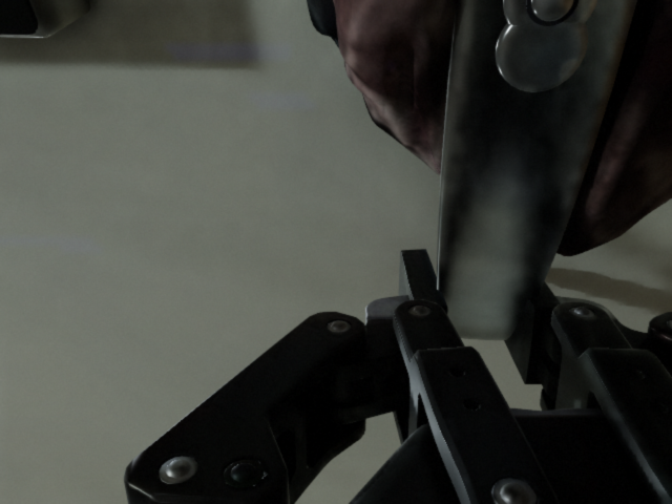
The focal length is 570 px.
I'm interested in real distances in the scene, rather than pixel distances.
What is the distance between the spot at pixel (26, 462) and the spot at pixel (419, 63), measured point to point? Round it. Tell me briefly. Approximately 42 centimeters.
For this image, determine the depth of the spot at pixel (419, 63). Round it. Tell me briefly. 10 centimeters, roughly.
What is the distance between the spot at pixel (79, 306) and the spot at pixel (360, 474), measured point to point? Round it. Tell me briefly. That's roughly 19 centimeters.
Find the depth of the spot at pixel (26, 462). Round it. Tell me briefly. About 40 centimeters from the camera.
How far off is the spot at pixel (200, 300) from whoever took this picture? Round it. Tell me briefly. The camera is 25 centimeters from the spot at pixel (200, 300).
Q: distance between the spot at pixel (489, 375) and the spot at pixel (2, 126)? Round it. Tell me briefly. Looks like 19 centimeters.
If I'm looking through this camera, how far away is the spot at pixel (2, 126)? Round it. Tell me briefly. 20 centimeters.
